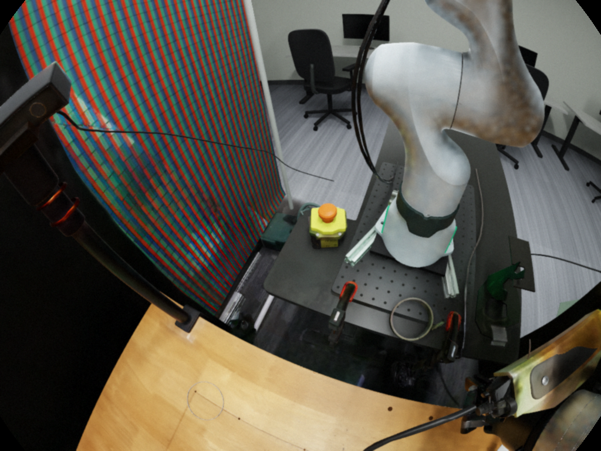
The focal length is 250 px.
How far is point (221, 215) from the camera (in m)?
1.106
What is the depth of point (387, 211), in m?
0.463
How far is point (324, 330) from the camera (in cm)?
123.3
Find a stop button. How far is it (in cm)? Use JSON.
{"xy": [331, 226], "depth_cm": 52.5}
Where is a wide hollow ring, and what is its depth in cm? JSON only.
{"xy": [431, 323], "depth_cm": 38.3}
